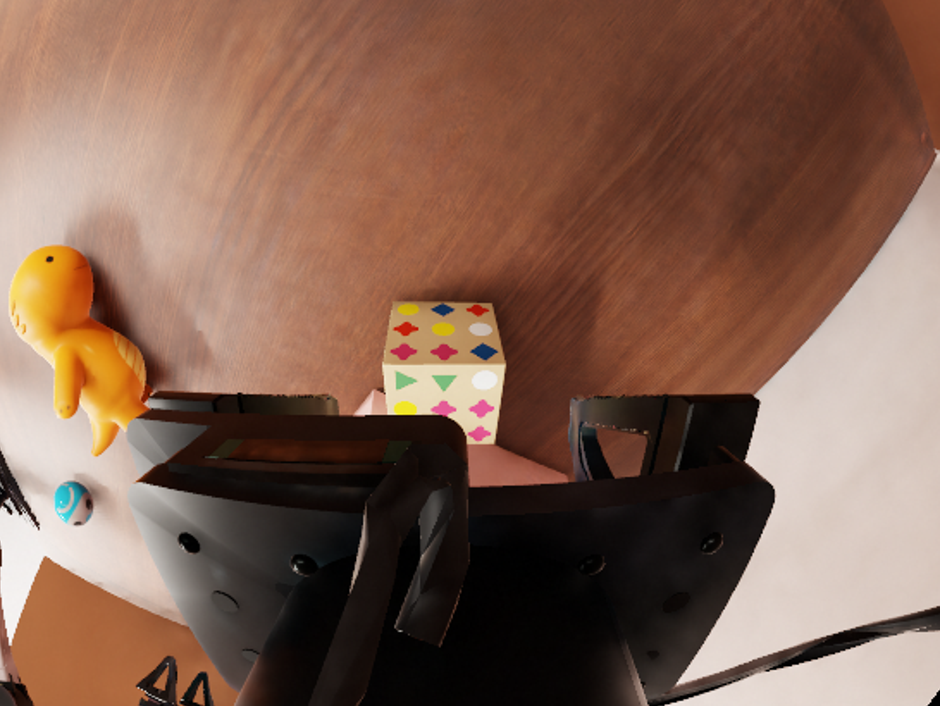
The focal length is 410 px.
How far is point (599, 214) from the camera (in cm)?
20.1
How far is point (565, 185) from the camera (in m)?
0.191
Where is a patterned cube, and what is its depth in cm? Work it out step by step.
Pixel: (445, 376)
Opposite edges: (384, 370), (504, 374)
Size in pixels = sqrt((504 - 384)^2 + (374 - 370)^2) = 120 px
True size ≈ 5.4 cm
Depth = focal length * true size / size in pixels = 410 * 5.4 / 120 = 18.4 cm
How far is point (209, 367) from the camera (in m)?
0.243
